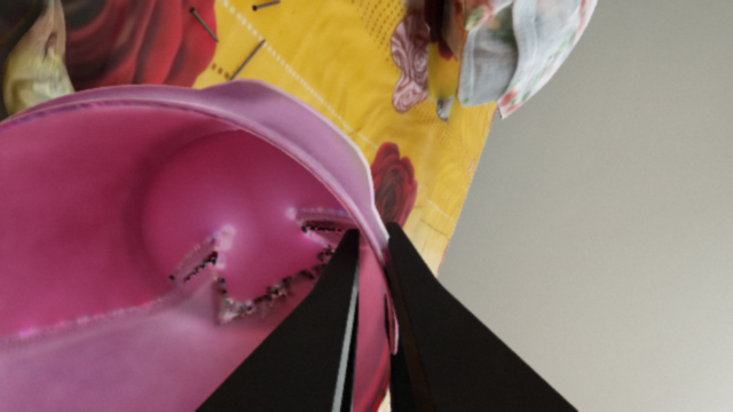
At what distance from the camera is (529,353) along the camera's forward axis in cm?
153.8

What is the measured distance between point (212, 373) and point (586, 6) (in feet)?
2.087

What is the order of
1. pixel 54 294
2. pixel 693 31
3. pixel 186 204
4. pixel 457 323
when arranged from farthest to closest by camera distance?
pixel 693 31 > pixel 186 204 > pixel 54 294 > pixel 457 323

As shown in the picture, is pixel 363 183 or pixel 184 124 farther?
pixel 184 124

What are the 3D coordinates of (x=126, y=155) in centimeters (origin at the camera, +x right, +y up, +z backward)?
(-8.5, 1.8, -15.5)

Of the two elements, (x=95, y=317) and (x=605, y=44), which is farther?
(x=605, y=44)

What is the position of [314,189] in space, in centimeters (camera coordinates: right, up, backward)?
(-2.1, 0.7, -17.4)

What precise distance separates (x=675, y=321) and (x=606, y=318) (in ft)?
0.664

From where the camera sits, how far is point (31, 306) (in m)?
0.133

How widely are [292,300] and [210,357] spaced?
39 millimetres

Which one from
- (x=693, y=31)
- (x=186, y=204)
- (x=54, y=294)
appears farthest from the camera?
(x=693, y=31)

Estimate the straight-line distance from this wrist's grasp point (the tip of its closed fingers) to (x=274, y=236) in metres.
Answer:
0.074

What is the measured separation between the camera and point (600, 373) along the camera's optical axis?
146.7 centimetres

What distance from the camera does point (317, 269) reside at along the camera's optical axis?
18.2cm

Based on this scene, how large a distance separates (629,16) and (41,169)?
194.6 centimetres

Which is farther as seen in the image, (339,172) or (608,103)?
(608,103)

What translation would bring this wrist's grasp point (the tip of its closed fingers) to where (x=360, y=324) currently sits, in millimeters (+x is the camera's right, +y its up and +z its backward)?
(-4, -29, -26)

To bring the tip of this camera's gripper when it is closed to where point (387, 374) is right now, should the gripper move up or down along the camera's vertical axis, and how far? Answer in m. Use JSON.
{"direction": "down", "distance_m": 0.028}

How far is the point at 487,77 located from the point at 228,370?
0.576 meters

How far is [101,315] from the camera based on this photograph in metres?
0.156

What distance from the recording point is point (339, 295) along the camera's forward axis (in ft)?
0.259

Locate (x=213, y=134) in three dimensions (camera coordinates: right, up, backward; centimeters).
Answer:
(-6.0, 2.8, -17.0)

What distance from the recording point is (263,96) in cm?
9.1

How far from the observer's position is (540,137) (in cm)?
163.1

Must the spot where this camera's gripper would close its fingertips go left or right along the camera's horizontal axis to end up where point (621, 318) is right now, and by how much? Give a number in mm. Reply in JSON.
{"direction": "right", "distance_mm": 860}

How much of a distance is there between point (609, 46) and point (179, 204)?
5.993 ft

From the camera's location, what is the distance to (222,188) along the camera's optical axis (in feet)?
0.574
